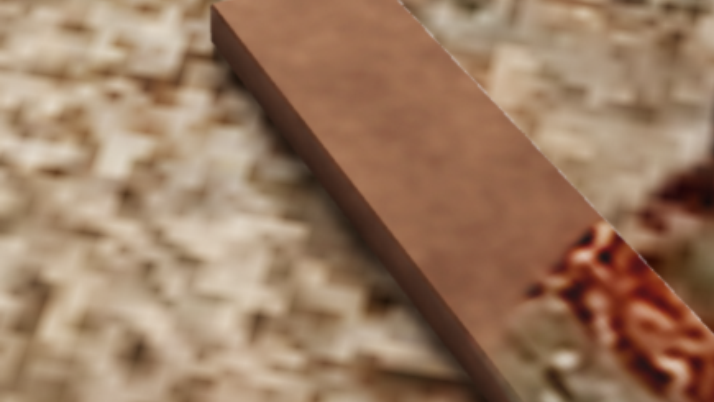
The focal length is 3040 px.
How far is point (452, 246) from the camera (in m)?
0.496
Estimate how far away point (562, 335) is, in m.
0.483
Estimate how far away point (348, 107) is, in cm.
51.7
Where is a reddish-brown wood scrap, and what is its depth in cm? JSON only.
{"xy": [486, 256], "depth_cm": 49.5}
